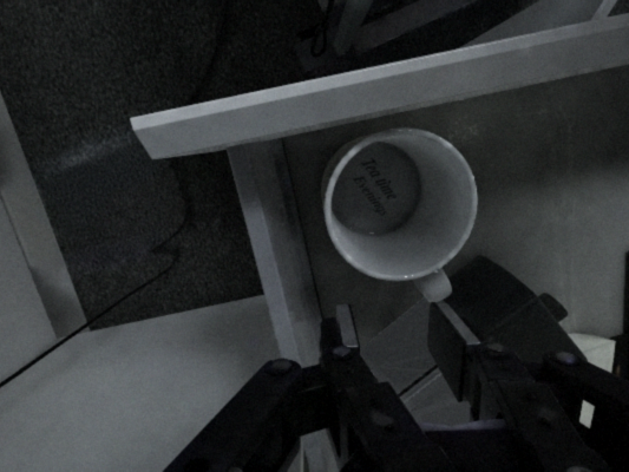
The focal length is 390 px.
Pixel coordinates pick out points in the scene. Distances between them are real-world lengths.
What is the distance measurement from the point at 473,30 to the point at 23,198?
3.751 feet

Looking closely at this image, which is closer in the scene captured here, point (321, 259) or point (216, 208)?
point (321, 259)

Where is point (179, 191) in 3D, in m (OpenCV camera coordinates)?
(-0.341, -0.113, 1.013)

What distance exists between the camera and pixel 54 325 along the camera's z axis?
3.177 ft

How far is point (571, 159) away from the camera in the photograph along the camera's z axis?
323 mm

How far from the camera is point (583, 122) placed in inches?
12.43

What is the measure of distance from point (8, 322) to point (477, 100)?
3.202 feet

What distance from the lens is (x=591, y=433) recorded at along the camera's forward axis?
0.11 metres

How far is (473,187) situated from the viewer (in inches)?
8.77

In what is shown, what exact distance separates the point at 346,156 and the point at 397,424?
15.9cm

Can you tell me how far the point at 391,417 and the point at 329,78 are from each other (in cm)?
14.4

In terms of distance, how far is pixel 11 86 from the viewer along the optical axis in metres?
0.94

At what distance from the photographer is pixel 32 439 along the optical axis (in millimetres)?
587

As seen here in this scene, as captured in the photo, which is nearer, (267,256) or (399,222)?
(267,256)

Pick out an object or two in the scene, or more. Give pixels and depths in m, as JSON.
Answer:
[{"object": "mug", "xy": [405, 197], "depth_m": 0.317}]

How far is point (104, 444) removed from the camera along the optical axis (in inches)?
21.23

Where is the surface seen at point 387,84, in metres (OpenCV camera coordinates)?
(0.034, -0.070, 0.181)

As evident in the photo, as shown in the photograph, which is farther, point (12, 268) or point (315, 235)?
point (12, 268)
